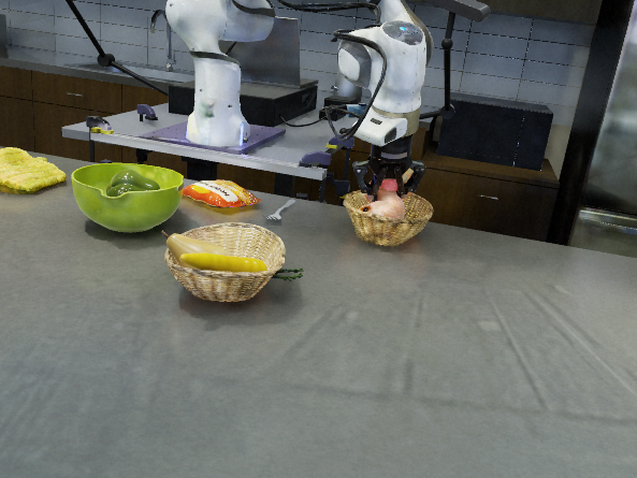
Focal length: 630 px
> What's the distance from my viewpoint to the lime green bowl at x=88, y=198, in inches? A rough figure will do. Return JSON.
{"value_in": 41}
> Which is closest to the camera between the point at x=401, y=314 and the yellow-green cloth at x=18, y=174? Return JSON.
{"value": "point at x=401, y=314"}
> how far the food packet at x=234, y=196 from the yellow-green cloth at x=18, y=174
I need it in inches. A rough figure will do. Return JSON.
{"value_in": 17}
